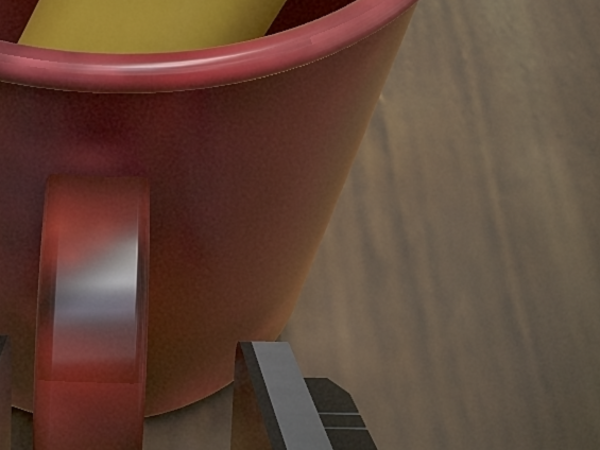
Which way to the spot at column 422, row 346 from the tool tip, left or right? Easy: right.
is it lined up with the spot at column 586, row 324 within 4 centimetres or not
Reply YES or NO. NO
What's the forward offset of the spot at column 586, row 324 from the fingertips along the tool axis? 5.0 centimetres along the approach axis.
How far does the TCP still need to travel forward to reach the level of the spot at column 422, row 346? Something like 4.5 centimetres.
